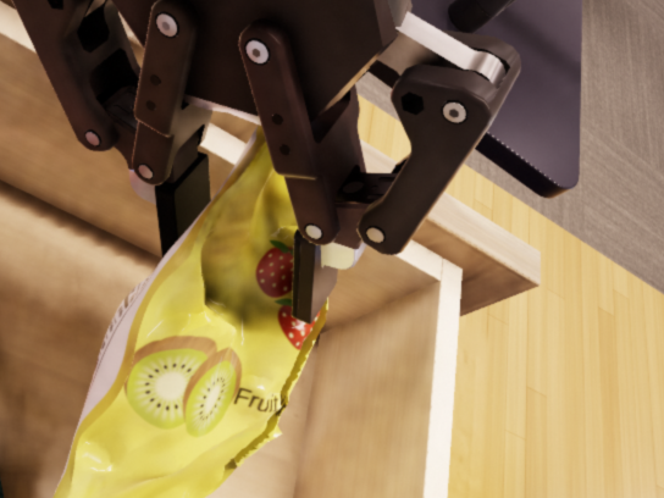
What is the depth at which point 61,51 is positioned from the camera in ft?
0.75

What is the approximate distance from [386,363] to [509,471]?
1.25 meters

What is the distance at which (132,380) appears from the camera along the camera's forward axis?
0.24 meters

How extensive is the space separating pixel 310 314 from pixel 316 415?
156 mm

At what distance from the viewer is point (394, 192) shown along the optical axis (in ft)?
0.69

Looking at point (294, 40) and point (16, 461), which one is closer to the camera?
point (294, 40)

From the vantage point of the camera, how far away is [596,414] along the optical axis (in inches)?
69.23

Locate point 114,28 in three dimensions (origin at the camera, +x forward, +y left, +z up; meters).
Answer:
(0.246, 0.065, 0.066)

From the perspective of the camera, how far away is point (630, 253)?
2.08m

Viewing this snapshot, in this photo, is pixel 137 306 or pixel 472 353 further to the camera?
pixel 472 353

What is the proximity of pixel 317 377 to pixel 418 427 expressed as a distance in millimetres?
88

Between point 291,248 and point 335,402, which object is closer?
point 291,248

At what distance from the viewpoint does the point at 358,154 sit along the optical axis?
9.38 inches

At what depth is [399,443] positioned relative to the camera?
1.137 ft

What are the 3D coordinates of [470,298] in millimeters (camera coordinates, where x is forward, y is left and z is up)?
(406, -67, -24)

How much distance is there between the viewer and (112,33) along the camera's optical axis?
0.24 m

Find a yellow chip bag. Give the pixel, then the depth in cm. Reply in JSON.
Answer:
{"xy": [198, 398], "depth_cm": 25.2}

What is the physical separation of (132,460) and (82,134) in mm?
99
